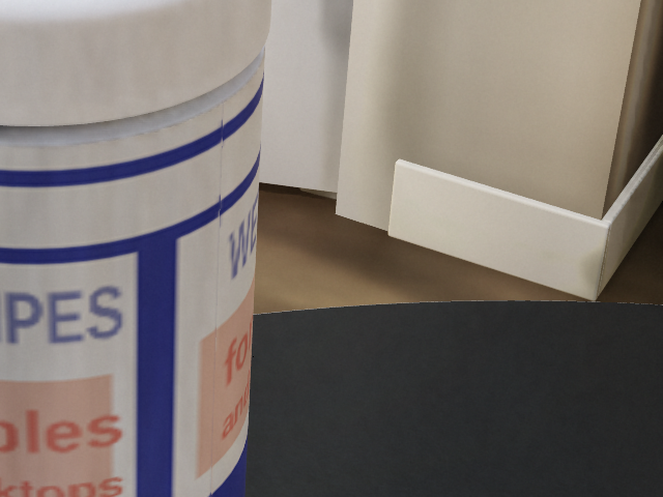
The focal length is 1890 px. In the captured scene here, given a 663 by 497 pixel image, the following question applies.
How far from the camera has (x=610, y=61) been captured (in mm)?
1901

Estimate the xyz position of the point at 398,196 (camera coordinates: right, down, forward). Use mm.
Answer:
(74, -58, 2099)

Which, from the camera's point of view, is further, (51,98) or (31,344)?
(31,344)

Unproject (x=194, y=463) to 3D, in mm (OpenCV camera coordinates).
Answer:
(-33, 52, 456)

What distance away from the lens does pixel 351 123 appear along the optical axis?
2093 millimetres

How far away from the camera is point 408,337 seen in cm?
64.4

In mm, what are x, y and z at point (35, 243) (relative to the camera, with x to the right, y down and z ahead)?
(-63, -1, 401)

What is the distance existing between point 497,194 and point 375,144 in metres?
0.15

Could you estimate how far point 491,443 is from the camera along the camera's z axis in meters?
0.60

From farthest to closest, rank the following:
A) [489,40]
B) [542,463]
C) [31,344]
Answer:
[489,40], [542,463], [31,344]

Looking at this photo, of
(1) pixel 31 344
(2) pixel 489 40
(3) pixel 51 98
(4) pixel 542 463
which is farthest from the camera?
(2) pixel 489 40

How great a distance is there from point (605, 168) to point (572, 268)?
0.424 feet

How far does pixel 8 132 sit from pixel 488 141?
1649 millimetres

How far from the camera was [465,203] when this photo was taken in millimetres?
2060

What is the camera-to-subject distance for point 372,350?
636 mm

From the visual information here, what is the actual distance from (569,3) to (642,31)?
81mm

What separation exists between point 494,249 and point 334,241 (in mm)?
182

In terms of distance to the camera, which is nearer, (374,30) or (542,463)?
(542,463)

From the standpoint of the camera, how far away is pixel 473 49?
1970 millimetres

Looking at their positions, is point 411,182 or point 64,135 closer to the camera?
point 64,135

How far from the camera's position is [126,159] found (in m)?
0.40

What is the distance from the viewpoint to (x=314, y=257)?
208.7 centimetres

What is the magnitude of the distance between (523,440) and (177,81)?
0.25 meters
